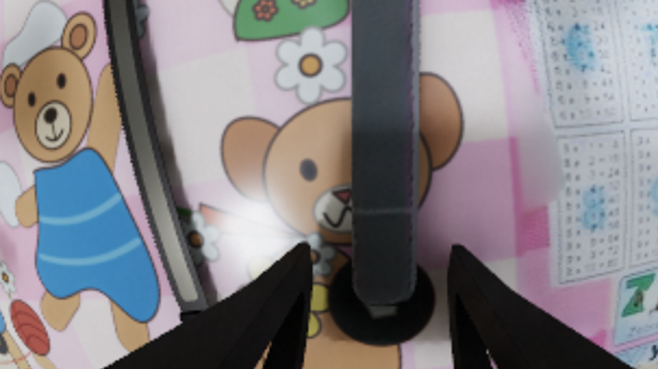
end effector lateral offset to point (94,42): left 0.10 m
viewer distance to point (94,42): 0.11 m
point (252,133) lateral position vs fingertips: left 0.04 m
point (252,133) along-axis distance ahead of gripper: 0.02 m
